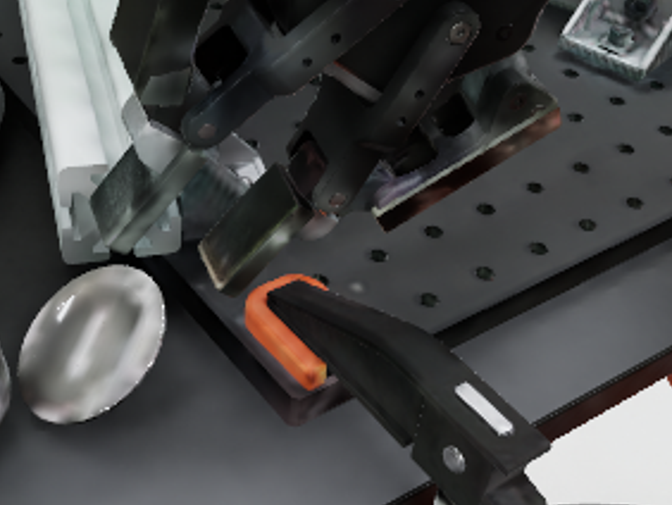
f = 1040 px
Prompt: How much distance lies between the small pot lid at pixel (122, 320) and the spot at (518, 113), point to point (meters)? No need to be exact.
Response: 0.13

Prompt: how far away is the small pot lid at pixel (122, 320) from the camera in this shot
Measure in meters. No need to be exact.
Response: 0.31

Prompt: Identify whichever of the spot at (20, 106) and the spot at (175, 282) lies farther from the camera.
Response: spot at (20, 106)

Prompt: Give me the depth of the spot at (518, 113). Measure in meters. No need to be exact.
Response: 0.30

